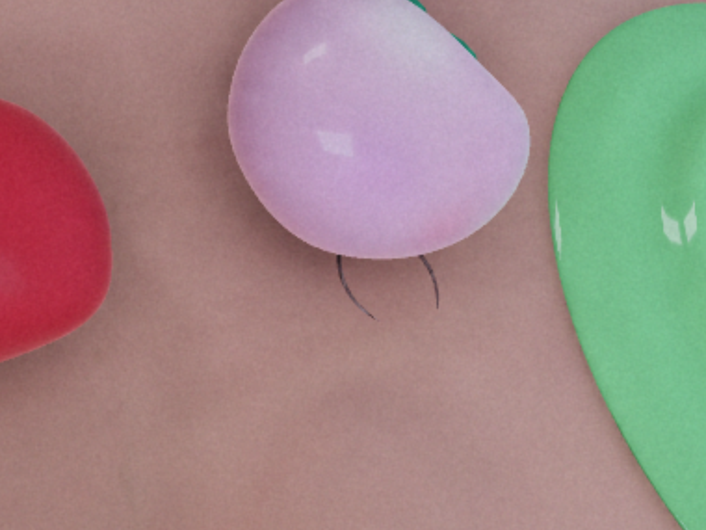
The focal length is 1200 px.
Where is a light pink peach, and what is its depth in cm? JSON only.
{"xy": [391, 172], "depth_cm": 23.4}
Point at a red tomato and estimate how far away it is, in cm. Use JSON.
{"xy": [15, 235], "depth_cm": 20.5}
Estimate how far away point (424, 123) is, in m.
0.23
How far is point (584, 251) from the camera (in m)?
0.29
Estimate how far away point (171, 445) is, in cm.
25.1
